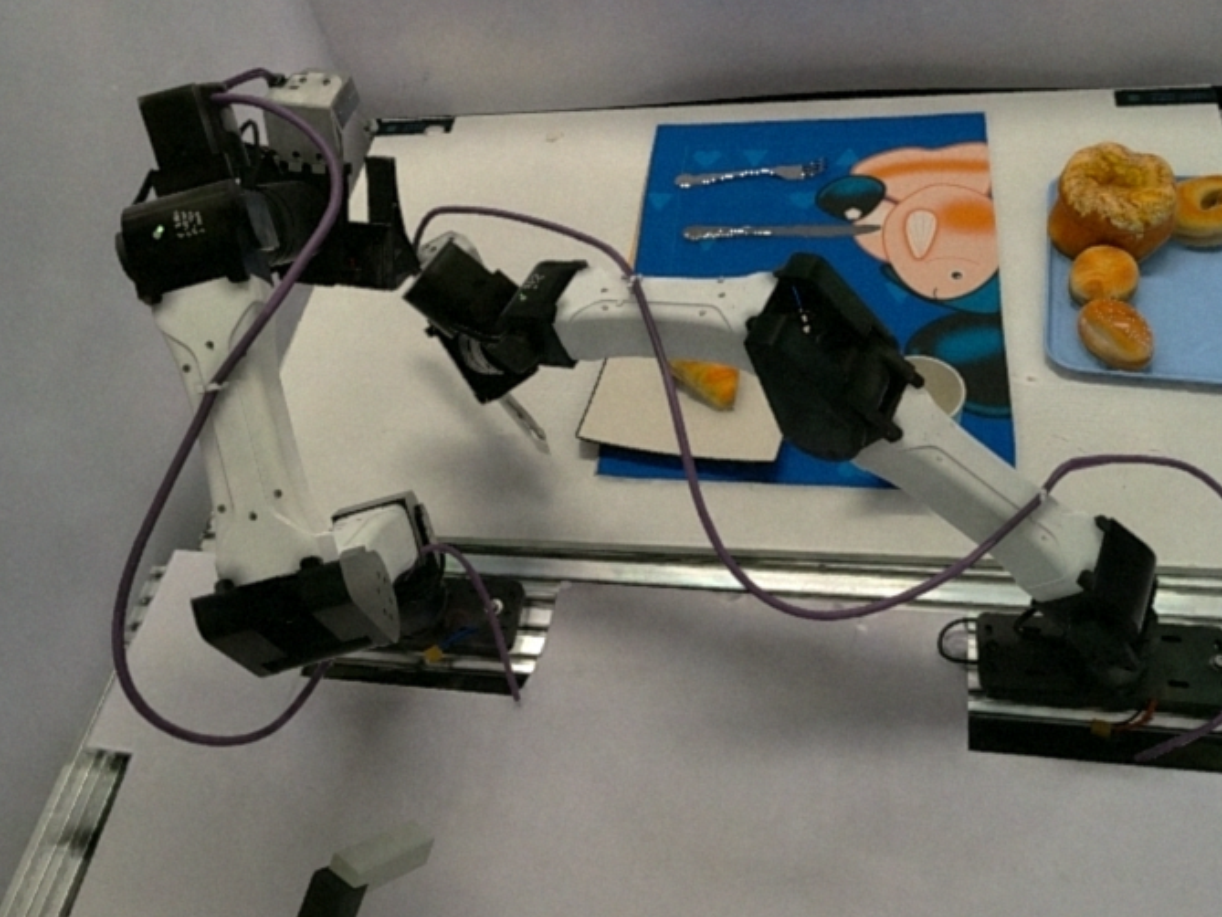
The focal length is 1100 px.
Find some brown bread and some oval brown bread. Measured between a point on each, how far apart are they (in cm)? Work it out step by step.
Brown bread: at (1118, 214), depth ≈ 114.7 cm
Oval brown bread: at (1135, 349), depth ≈ 109.9 cm
Gap across the image ≈ 14.4 cm
Depth gap = 114.7 − 109.9 = 4.8 cm
Straight-line distance = √(gap across the image² + depth gap²) = √(14.4² + 4.8²) = 15.2 cm
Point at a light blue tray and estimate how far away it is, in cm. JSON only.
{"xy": [1219, 304], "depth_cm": 115.6}
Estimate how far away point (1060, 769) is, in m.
0.894
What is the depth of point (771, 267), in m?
1.294
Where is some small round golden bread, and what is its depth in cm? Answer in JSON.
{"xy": [1106, 263], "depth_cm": 115.7}
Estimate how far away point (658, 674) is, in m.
1.001
